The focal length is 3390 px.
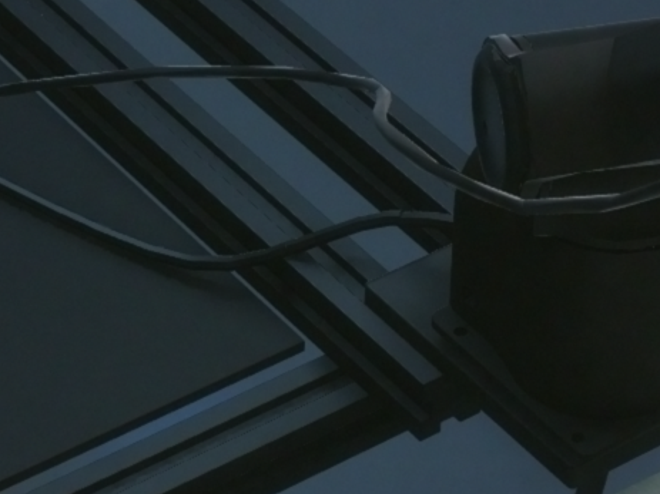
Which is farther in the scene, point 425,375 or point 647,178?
point 425,375

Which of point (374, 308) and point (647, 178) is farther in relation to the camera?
point (374, 308)

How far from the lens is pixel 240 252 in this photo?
137.6 cm

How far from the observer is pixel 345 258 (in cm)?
134.4

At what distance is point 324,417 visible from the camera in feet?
4.322

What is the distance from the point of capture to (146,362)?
52.35 inches

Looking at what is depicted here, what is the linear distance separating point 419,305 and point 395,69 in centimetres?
140.9

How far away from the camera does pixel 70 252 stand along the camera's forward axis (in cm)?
138.0

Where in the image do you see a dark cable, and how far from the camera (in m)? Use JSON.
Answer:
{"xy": [385, 221], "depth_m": 1.323}

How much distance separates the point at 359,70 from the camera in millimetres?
1441

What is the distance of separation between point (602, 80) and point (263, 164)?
28.5cm

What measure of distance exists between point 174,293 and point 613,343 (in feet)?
0.708

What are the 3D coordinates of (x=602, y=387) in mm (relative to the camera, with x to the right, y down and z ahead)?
(99, 51, 1238)

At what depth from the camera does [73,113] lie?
1.453 meters

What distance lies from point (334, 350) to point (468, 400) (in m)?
0.061

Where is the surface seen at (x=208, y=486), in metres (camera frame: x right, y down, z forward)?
(-0.046, 0.092, 1.296)

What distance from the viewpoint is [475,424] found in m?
2.389
